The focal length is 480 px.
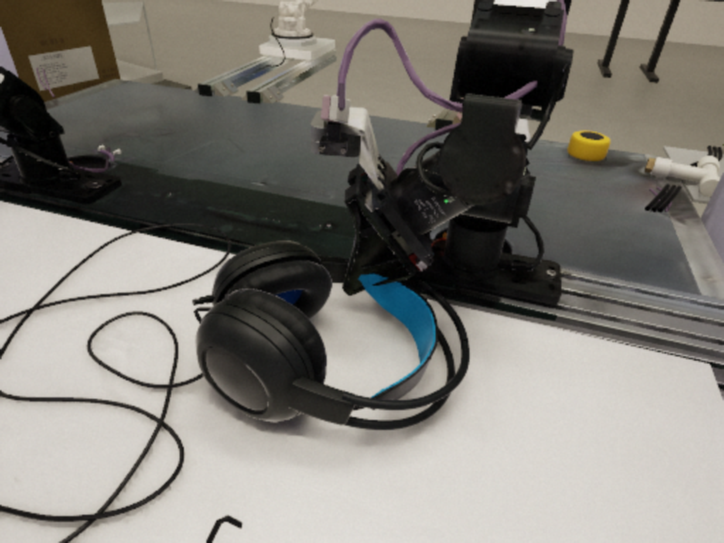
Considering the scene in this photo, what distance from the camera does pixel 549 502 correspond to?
0.344 meters

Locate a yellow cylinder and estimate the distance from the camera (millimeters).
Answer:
[587,150], 836 millimeters

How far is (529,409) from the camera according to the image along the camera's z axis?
41.0cm

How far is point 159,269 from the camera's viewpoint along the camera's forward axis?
549mm

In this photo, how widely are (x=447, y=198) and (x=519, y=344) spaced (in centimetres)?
17.2

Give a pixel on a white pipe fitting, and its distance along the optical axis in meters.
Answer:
(665, 167), 0.787 meters

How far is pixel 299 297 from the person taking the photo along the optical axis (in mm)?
458

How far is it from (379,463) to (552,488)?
127 mm

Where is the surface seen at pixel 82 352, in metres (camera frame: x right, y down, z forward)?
(-0.255, 0.074, 0.442)

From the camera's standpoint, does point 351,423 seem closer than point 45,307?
Yes

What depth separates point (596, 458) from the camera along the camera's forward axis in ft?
1.228

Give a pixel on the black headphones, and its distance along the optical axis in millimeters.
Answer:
[273,304], 357 millimeters

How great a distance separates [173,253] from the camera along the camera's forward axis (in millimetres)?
575

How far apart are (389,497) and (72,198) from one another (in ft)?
1.900

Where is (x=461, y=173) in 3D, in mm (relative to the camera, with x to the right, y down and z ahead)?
(68, -67, 329)

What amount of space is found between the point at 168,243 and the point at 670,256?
0.624 m

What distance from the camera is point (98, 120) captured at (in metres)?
0.921

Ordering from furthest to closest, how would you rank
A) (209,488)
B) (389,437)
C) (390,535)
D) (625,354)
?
(625,354)
(389,437)
(209,488)
(390,535)

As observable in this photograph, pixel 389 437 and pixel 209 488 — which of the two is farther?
pixel 389 437

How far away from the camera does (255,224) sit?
2.073ft
